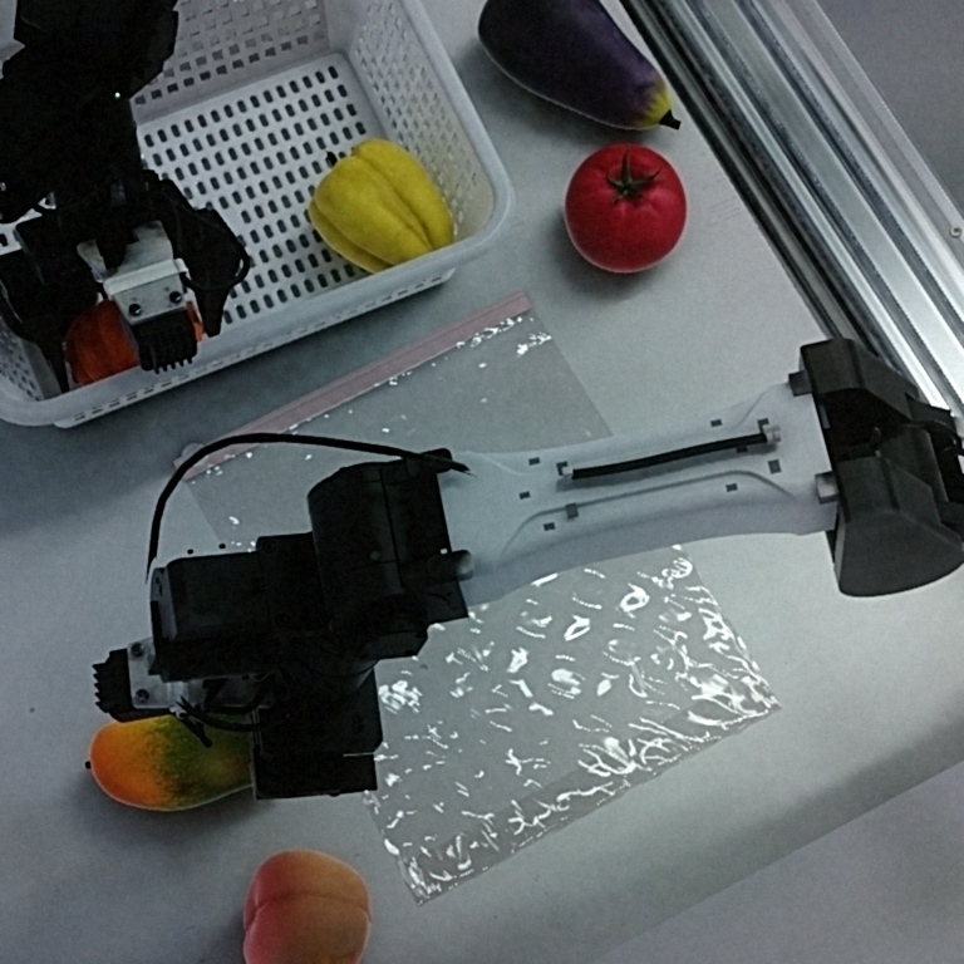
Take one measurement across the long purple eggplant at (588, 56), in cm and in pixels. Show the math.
True size ≈ 13.4 cm
Endpoints: (481, 11), (668, 90)
Size in the image = √((668 - 481)² + (90 - 11)²) = 203 px
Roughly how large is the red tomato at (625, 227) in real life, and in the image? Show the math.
True size ≈ 8.2 cm
Endpoints: (625, 144), (625, 272)
Size in the image = 272 - 144 = 128 px
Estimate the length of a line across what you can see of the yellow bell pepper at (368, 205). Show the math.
True size ≈ 8.0 cm
Endpoints: (315, 226), (431, 181)
Size in the image = √((431 - 315)² + (226 - 181)²) = 124 px
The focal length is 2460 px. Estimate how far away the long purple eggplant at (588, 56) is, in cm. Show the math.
Distance = focal length × true size / size in the image = 2460 × 13.4 / 203 = 162.4 cm
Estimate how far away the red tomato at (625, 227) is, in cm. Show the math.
Distance = focal length × true size / size in the image = 2460 × 8.2 / 128 = 157.6 cm
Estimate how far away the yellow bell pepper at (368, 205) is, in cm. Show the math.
Distance = focal length × true size / size in the image = 2460 × 8.0 / 124 = 158.7 cm
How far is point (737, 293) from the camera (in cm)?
160.3
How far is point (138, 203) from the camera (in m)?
1.456
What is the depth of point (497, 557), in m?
1.128
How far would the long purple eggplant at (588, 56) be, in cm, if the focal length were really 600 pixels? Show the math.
Distance = focal length × true size / size in the image = 600 × 13.4 / 203 = 39.6 cm
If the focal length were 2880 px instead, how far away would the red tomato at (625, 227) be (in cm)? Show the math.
Distance = focal length × true size / size in the image = 2880 × 8.2 / 128 = 184.5 cm
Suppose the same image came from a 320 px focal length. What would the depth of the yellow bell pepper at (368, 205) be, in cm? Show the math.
Distance = focal length × true size / size in the image = 320 × 8.0 / 124 = 20.6 cm
